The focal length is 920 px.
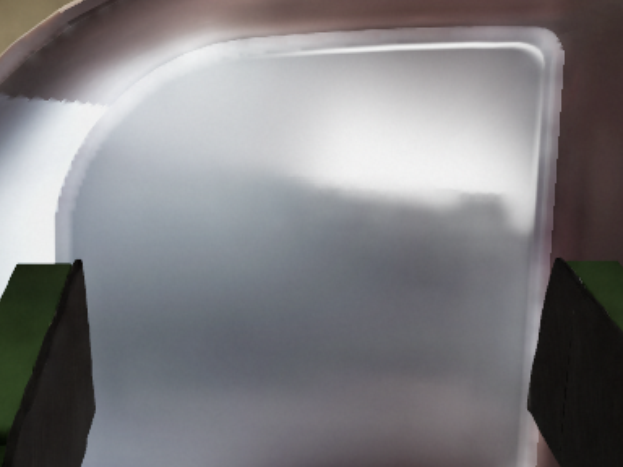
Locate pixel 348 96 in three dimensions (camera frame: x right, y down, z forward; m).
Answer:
(0.006, -0.023, 0.151)

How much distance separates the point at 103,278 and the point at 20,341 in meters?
0.05

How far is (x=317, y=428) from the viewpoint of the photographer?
0.531ft

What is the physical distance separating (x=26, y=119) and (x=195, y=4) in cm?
2.6

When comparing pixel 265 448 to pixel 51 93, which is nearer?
pixel 51 93

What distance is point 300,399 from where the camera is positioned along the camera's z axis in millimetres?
161

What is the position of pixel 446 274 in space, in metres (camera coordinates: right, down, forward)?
(0.023, 0.007, 0.158)

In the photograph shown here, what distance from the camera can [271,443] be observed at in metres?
0.16

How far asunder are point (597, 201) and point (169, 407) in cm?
7.8

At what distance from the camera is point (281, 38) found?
0.484 feet

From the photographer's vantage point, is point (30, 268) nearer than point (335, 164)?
Yes

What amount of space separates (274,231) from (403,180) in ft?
0.07

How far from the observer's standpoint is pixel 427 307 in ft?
0.52

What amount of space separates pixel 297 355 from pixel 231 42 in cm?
5.4

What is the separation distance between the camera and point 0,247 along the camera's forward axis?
127mm

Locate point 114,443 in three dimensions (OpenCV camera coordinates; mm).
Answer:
(-34, 36, 159)

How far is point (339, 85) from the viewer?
0.15m

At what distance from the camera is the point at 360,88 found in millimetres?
151

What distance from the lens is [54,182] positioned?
145 mm
